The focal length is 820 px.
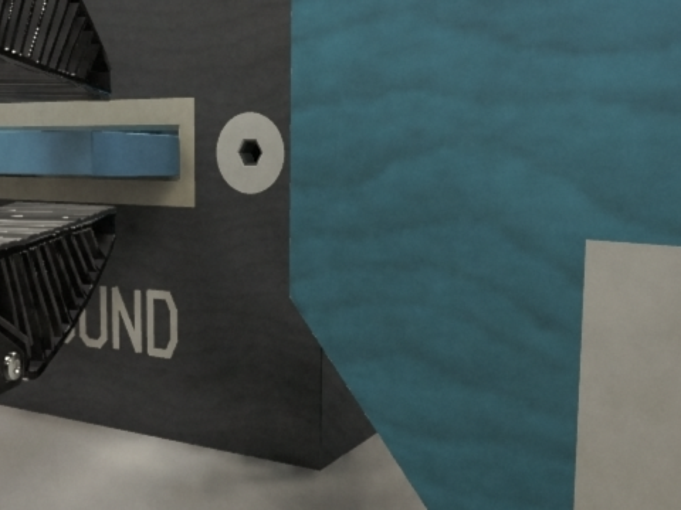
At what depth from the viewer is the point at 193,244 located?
0.214 meters

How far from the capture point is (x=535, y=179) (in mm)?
88

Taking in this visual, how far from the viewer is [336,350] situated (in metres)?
0.109

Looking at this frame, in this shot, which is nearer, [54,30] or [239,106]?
[54,30]

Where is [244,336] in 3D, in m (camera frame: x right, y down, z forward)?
(-0.024, 0.021, 0.209)

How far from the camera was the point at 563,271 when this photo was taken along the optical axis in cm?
8.7

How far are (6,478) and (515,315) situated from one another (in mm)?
153

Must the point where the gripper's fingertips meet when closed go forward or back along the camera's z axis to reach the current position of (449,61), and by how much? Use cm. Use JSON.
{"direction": "back", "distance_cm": 9.7}

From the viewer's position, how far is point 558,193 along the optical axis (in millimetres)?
87

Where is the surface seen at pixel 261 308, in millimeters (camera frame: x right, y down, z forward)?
(-20, 13, 206)

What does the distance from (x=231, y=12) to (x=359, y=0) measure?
0.108 metres

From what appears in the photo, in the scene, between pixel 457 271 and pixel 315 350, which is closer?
pixel 457 271

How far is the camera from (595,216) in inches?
3.31

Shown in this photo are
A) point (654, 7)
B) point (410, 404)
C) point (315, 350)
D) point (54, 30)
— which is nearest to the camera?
point (654, 7)

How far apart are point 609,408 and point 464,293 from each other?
0.81 inches

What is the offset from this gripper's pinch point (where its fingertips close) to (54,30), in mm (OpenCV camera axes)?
(9, -21, -29)

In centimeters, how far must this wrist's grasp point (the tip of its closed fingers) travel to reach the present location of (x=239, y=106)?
4.4

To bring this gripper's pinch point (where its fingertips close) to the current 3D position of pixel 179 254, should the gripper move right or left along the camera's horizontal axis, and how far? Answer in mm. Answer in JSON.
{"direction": "right", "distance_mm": 23}

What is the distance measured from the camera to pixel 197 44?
208mm

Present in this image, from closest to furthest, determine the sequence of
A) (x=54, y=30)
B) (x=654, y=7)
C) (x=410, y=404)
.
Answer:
1. (x=654, y=7)
2. (x=410, y=404)
3. (x=54, y=30)

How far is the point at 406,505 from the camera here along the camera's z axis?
0.605 feet

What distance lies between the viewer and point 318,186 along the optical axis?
0.109 metres

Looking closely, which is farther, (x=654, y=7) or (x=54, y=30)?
(x=54, y=30)

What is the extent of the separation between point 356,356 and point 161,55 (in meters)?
0.134

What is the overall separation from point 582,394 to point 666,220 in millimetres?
20

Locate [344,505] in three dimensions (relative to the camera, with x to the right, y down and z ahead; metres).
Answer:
(0.001, 0.056, 0.184)
